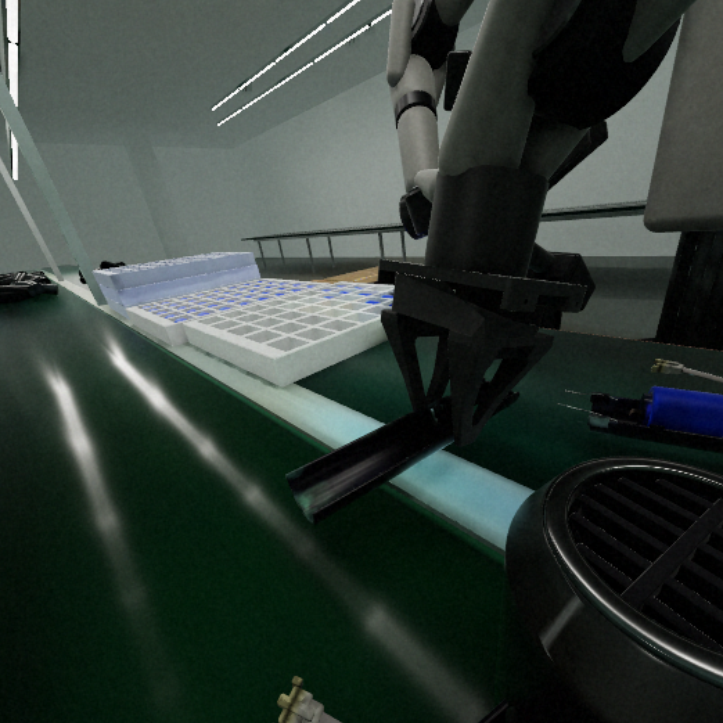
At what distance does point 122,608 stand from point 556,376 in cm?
37.3

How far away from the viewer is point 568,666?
0.06 m

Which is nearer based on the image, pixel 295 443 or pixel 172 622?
pixel 172 622

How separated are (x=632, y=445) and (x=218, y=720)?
277mm

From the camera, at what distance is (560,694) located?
0.06 meters

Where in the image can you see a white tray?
(292, 323)

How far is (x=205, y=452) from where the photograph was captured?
310 mm

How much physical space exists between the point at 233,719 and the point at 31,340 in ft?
3.36

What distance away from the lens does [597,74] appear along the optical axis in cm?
12.8

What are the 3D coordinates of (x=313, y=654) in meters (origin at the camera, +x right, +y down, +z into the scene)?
(-0.019, 0.130, 0.144)

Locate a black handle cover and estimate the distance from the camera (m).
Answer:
(328, 472), 0.195 m

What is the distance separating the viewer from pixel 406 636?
143 mm

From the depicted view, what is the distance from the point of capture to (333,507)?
0.533ft

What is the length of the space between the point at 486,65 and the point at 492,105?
0.041 ft

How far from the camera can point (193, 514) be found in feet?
0.79

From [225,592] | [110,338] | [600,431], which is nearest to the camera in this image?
[225,592]

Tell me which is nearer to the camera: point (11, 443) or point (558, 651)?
point (558, 651)

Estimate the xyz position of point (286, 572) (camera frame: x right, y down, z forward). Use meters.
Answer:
(-0.039, 0.117, 0.184)

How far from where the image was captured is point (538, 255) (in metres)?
0.21
